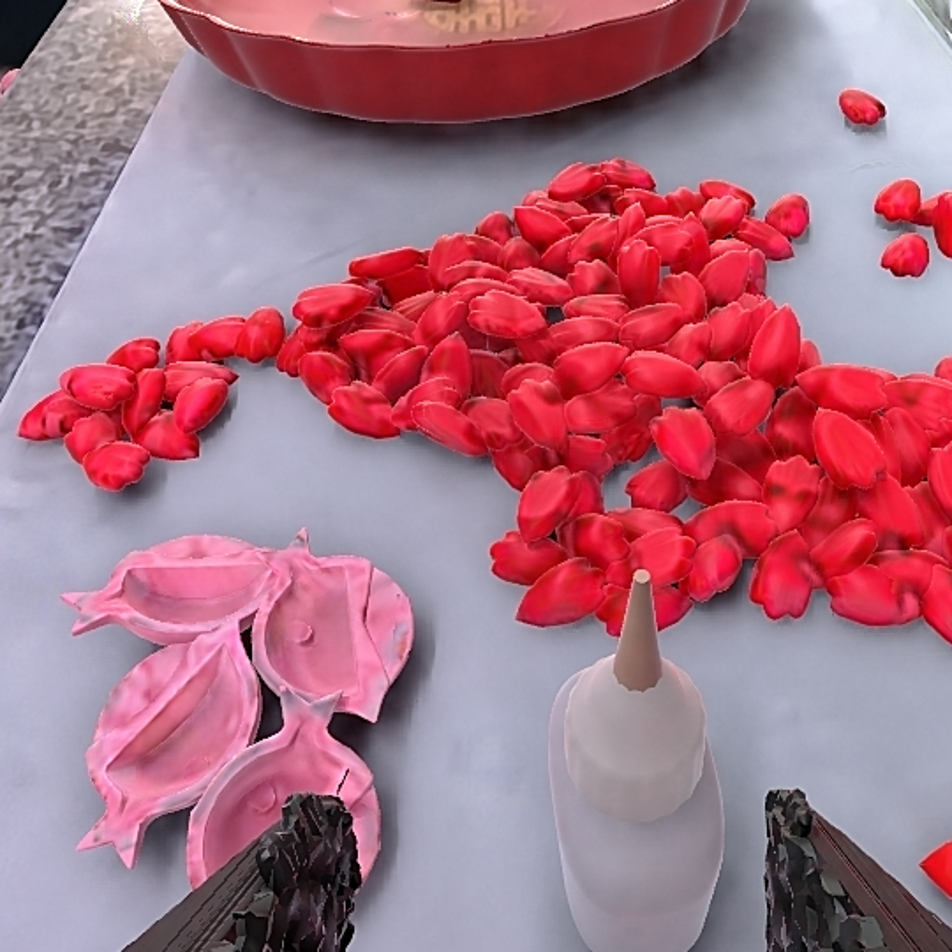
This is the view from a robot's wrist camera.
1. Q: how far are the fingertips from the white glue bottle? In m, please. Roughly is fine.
Approx. 0.02 m
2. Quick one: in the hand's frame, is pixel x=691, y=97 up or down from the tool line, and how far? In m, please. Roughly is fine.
0.07 m up
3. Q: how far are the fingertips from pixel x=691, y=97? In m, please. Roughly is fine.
Approx. 0.29 m
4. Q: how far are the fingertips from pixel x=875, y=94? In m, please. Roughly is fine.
Approx. 0.31 m
